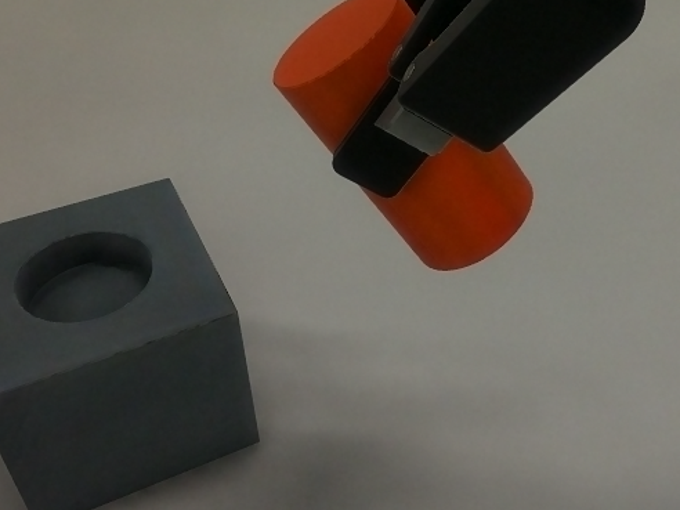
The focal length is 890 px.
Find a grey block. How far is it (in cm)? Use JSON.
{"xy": [112, 321], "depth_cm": 31.8}
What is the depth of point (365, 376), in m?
0.404
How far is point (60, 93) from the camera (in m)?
0.569
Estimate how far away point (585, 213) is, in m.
0.497
